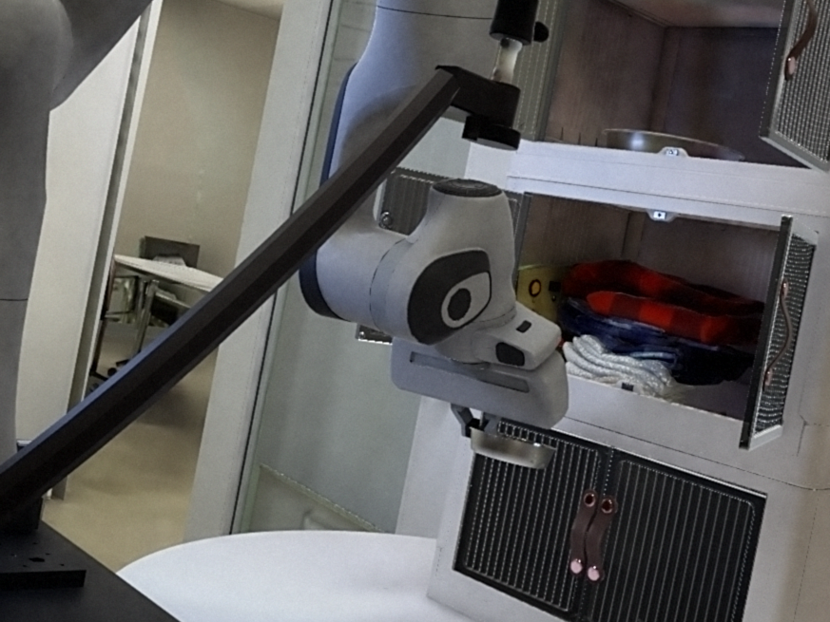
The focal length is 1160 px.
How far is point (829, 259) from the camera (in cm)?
113.4
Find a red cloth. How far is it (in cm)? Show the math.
Pixel: (589, 276)
Edge pixels: (563, 275), (738, 294)
Span in the image = √((738 - 563)² + (294 - 275)²) = 176 px
True span ≈ 21.7 cm
Depth = focal length · true span / span in the image = 1160 · 21.7 / 176 = 143.0 cm
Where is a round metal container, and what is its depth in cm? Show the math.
Pixel: (509, 443)
Edge pixels: (470, 438), (550, 458)
Span in the image = √((550 - 470)² + (458 - 438)²) = 82 px
True span ≈ 8.6 cm
Depth = focal length · true span / span in the image = 1160 · 8.6 / 82 = 121.7 cm
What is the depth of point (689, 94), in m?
1.60
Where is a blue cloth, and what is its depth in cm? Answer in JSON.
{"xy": [700, 371], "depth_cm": 136.2}
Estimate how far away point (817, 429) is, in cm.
113.0
